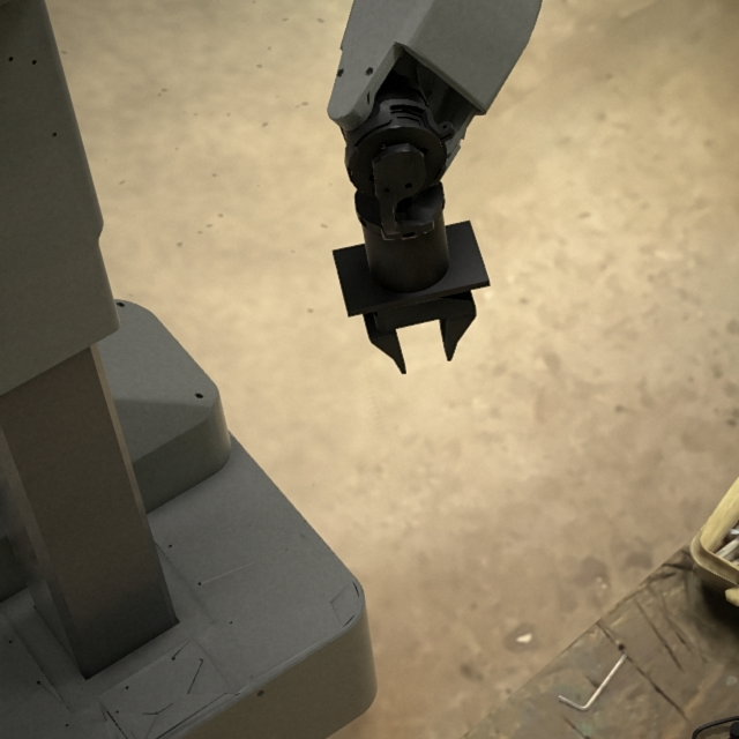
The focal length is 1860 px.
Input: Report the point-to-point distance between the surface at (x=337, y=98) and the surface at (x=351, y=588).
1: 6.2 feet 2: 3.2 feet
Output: 2
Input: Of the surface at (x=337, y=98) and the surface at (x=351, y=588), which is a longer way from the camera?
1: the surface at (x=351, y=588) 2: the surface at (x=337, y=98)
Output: 1
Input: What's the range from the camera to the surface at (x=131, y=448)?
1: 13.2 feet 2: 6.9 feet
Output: 2
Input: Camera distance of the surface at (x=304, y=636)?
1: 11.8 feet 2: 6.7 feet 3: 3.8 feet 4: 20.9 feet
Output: 2
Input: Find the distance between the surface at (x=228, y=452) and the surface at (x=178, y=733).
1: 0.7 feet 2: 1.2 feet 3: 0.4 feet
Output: 2
